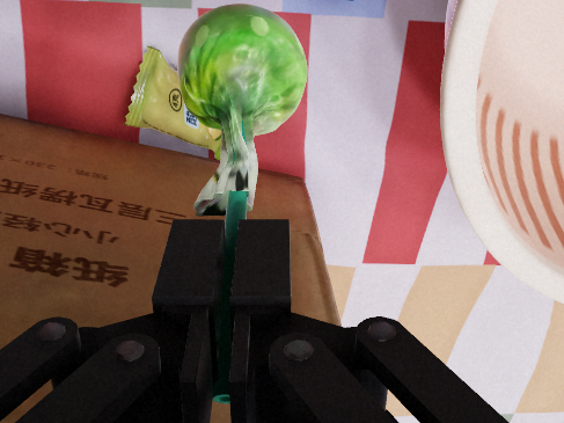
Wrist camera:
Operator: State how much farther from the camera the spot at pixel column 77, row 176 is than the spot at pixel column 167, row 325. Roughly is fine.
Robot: 14 cm
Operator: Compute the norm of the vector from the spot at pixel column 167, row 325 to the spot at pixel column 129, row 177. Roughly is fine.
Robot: 16 cm
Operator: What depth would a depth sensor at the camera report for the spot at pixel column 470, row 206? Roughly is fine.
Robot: 19 cm
